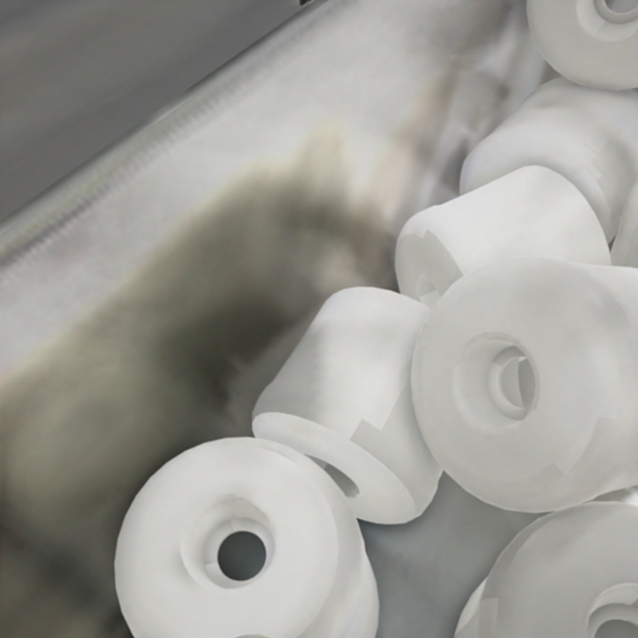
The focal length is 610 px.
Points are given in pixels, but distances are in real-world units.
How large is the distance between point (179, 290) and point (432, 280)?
87mm

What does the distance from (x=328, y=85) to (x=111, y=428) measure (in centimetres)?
10.2

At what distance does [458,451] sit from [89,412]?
0.085m

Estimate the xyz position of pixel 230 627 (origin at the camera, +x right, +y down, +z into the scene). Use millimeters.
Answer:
(-19, 66, 130)

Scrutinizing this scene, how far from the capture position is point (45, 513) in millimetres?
138

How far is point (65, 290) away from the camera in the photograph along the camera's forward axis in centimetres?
12.1

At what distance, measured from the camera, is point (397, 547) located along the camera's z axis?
0.189m

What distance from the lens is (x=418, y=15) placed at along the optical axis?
181mm

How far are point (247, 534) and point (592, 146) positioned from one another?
175mm

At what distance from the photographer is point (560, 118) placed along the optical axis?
221 millimetres

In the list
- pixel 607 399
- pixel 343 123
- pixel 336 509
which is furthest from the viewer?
pixel 343 123

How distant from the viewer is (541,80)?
273 mm

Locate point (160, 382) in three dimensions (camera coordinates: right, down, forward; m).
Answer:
(-0.039, 0.016, 0.152)

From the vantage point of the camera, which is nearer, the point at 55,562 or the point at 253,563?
the point at 55,562

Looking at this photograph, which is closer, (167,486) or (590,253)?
(167,486)

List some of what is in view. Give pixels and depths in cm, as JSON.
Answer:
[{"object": "rounded white cylinder", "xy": [187, 518], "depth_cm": 14.7}]

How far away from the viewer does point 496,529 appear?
189 millimetres

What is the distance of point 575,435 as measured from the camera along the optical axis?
0.121 meters
